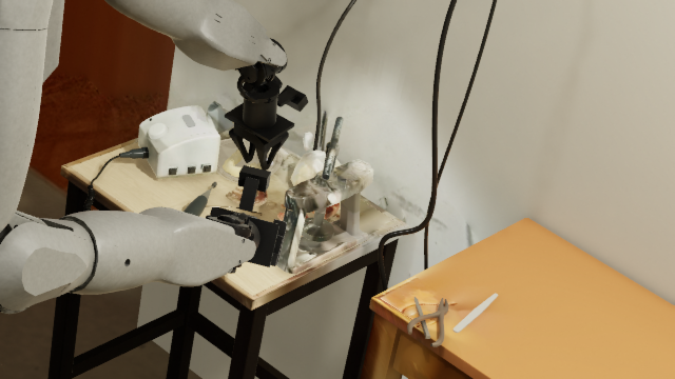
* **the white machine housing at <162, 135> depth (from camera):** 285 centimeters
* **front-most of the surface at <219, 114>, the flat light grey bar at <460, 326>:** The flat light grey bar at <460, 326>
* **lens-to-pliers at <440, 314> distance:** 243 centimeters
